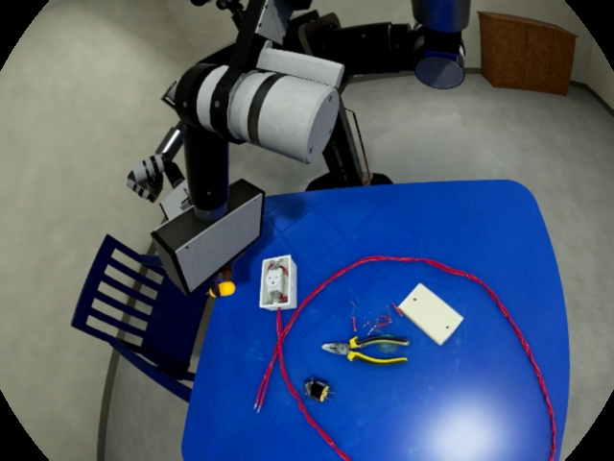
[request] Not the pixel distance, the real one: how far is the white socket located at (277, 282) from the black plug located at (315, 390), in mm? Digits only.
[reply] 224
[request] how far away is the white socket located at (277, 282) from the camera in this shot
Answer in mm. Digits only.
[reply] 473
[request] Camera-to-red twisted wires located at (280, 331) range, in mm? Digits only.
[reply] 452
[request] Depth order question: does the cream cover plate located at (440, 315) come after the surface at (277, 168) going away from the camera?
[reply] no
